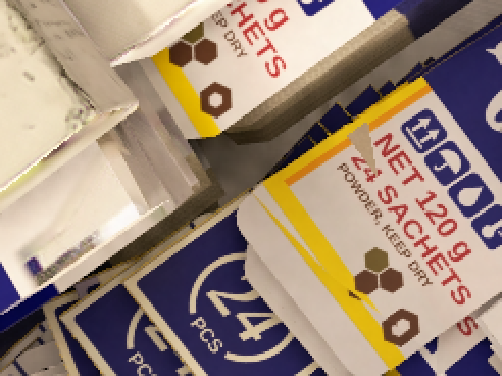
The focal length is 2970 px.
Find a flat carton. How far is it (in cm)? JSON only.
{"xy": [321, 291], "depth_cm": 123.4}
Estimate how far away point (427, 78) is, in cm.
126.8
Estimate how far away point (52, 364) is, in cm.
127.1
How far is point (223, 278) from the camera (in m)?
1.245
